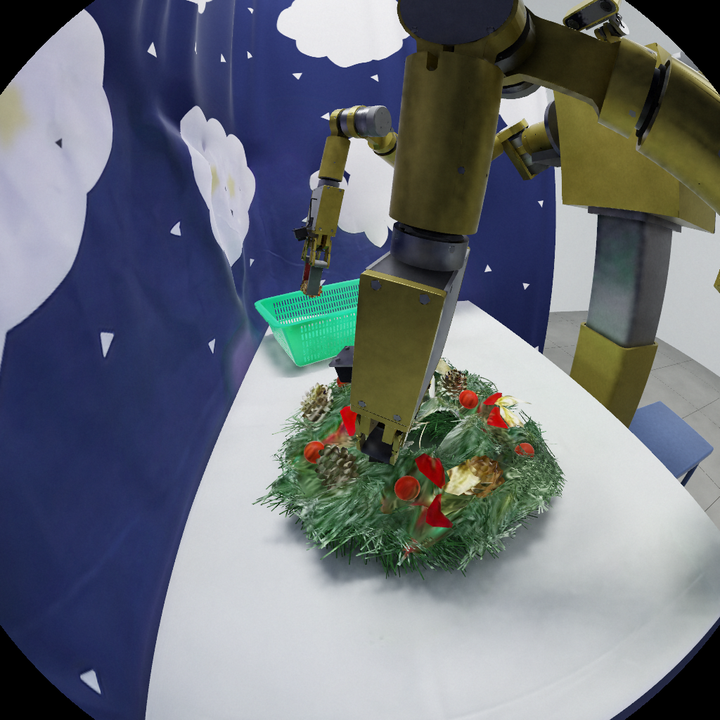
Is the frosted pine cone at [316, 399] more in the foreground than the green plastic basket at [290, 332]? True or false?
Answer:
true
Is the spot at [458, 680] or the spot at [213, 465] the nearer one?
Answer:
the spot at [458, 680]
camera to the spot at [407, 361] distance pls
(in m)
Answer:
0.152 m
